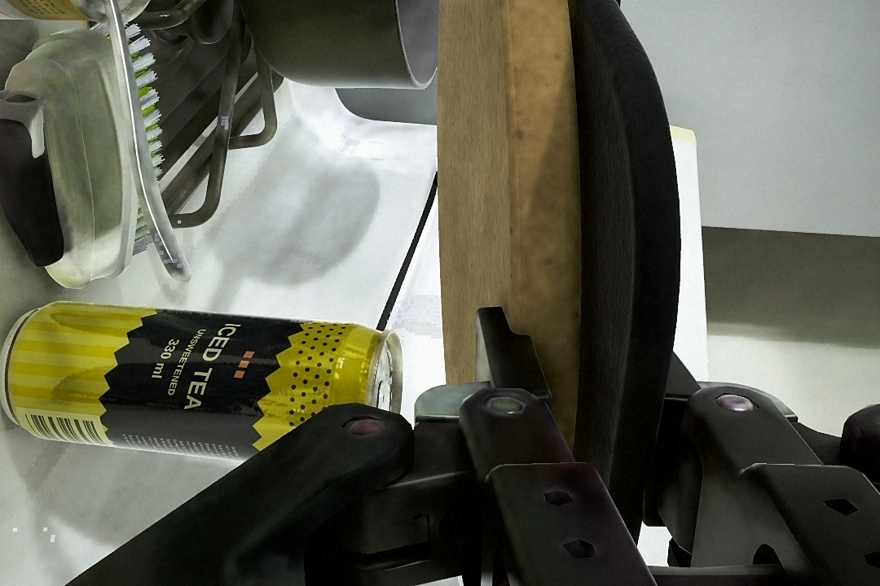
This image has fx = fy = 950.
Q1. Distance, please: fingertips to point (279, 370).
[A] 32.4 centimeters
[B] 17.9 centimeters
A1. B

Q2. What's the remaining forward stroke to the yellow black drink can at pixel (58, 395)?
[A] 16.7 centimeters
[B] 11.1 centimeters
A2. A

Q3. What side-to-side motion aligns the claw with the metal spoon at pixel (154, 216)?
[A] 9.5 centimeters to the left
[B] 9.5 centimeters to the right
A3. A

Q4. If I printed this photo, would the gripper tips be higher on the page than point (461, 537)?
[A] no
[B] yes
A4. B

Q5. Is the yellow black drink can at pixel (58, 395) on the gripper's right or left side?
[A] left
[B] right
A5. A

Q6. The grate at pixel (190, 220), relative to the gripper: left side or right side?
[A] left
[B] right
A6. A

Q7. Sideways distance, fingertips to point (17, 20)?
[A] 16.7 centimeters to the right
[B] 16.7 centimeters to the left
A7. B

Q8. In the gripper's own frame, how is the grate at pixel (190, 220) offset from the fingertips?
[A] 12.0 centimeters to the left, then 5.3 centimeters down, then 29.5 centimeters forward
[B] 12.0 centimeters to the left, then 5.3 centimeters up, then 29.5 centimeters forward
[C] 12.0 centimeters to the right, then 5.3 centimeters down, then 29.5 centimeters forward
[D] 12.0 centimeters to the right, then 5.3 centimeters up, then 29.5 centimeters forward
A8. A

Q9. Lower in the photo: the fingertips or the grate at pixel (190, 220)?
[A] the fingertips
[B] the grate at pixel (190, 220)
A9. A

